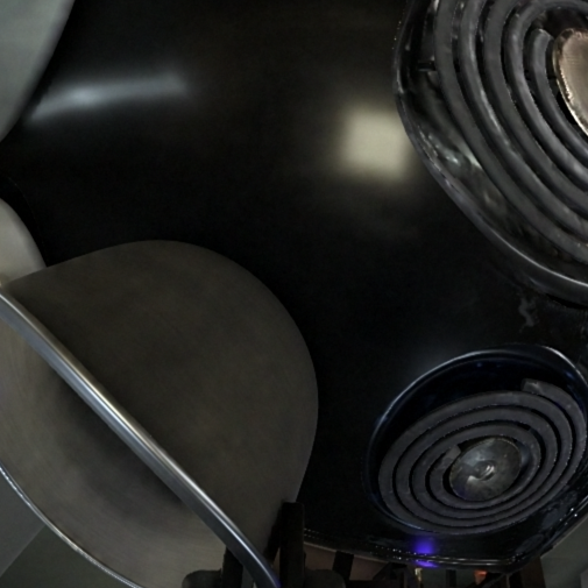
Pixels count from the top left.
How much depth separates the metal bowl at 199,430 from point 163,264? A rough figure will do. -> Roughly 4 cm.
How much depth separates point 495,32 from point 419,96? A rough figure will do. -> Roughly 4 cm.
How much depth separates point 489,62 from point 112,105? A rough figure will do. -> Roughly 5 cm.
How much depth separates point 198,317 from point 4,353? A rough figure will do. -> Roughly 3 cm.
How much distance lies between point 198,317 and the metal bowl at 199,430, point to point? A rough figure will do. -> Roughly 4 cm.
